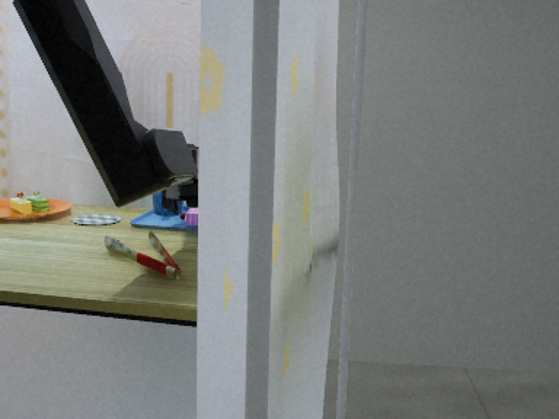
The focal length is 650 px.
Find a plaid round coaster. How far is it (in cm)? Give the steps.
Pixel: (101, 217)
Edge pixels: (72, 219), (121, 219)
Apparent size = 121 − 72 = 49 px
Physical size ≈ 10.9 cm
Depth = focal length × physical size ÷ apparent size = 650 × 10.9 ÷ 49 = 144.6 cm
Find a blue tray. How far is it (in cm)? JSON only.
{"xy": [143, 221], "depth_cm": 147.5}
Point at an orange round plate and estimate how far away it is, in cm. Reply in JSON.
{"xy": [0, 211], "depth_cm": 153.1}
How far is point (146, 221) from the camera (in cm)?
147.6
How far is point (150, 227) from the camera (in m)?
1.409
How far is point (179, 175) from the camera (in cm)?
102.9
